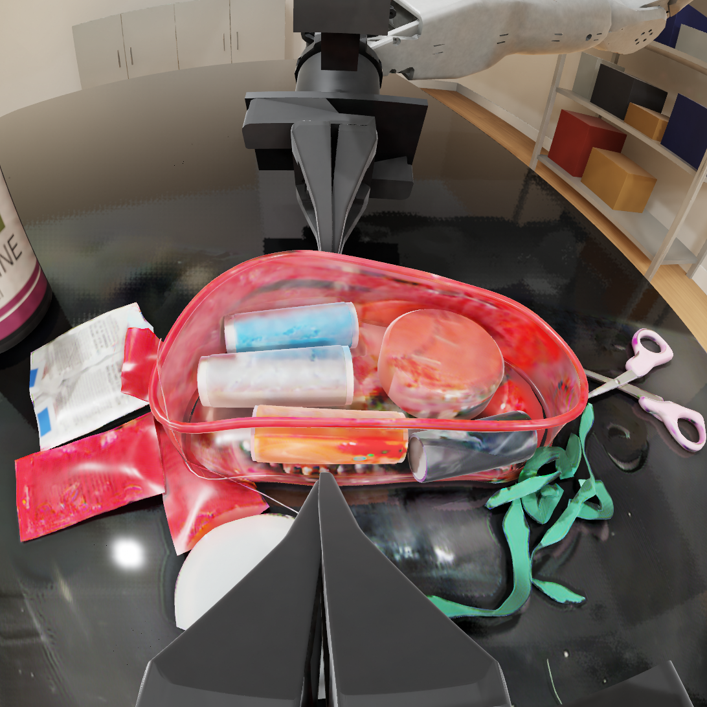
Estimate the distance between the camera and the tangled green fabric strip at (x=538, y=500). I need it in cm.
14.4
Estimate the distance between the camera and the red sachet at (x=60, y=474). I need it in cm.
12.8
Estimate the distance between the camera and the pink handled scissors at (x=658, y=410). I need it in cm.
16.9
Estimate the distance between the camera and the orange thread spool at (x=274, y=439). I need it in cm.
12.3
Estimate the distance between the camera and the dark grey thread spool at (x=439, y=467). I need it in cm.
12.9
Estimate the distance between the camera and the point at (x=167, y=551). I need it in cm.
12.3
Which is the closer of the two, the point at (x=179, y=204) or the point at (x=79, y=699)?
point at (x=79, y=699)
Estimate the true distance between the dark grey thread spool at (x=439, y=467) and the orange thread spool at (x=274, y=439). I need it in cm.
5.4
